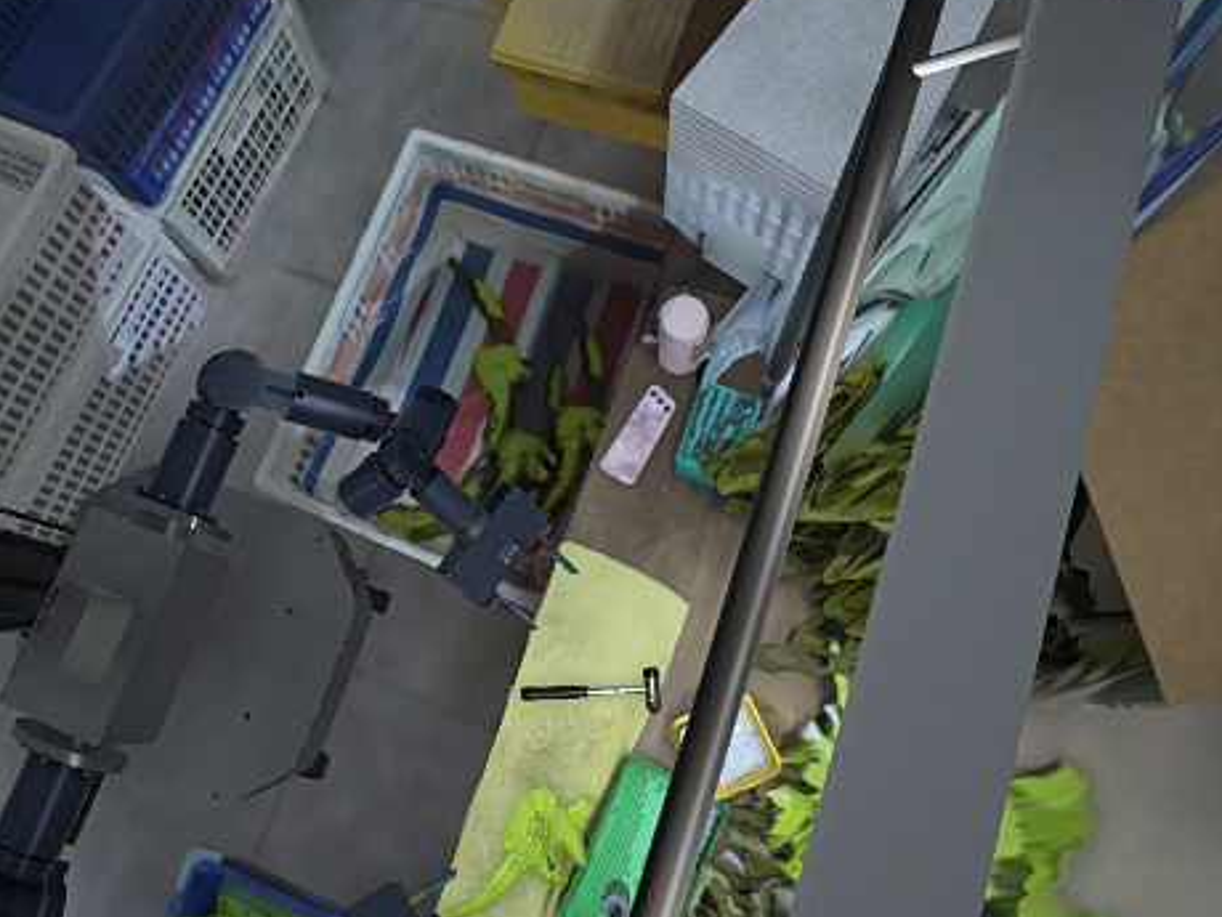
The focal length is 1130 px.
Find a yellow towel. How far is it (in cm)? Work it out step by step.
Pixel: (545, 737)
Opposite edges: (554, 778), (627, 566)
Size in pixels = √((627 - 554)² + (778 - 566)²) = 224 px
Real size ≈ 32.3 cm
Depth = focal length · real size / size in pixels = 1130 · 32.3 / 224 = 162.9 cm
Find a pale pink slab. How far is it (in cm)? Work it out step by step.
Pixel: (628, 458)
Opposite edges: (613, 477), (666, 394)
Size in pixels = √((666 - 613)² + (477 - 394)²) = 98 px
Real size ≈ 15.7 cm
Depth = focal length · real size / size in pixels = 1130 · 15.7 / 98 = 181.0 cm
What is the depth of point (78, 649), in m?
1.41
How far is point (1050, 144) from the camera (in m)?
0.68
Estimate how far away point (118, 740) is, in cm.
161.1
